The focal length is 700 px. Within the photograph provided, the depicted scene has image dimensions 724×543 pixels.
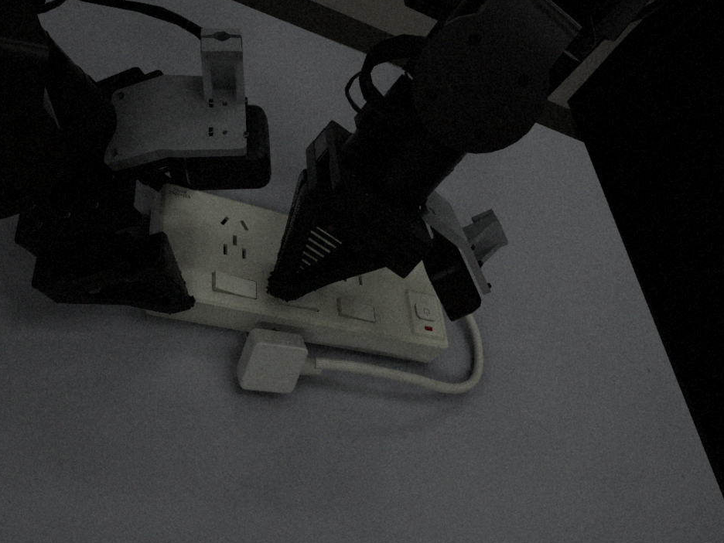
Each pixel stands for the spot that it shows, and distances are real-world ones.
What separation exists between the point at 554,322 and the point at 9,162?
491 mm

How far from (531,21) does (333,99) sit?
1.237 ft

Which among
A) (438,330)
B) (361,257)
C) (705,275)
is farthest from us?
(705,275)

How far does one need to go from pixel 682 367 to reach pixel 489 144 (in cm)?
166.8

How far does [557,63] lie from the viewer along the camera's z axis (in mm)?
1825

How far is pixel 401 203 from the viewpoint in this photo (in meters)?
0.390

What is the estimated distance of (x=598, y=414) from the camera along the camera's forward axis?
23.22 inches

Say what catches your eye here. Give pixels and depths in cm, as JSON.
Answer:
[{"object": "white power cord", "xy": [442, 385], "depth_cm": 47.8}]

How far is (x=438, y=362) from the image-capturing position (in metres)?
0.529

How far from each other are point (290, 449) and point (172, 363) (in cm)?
8.8

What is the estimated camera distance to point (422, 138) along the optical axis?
1.215 ft

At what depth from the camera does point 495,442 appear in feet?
1.688

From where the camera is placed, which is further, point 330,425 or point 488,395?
point 488,395

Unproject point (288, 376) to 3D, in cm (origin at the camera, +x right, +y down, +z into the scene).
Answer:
(-4.4, 6.4, 42.7)

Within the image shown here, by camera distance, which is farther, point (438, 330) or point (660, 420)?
point (660, 420)

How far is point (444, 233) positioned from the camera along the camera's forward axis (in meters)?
0.400

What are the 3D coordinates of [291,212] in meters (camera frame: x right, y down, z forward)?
(-0.042, -0.035, 0.418)

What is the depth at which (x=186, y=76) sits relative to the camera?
14.05 inches
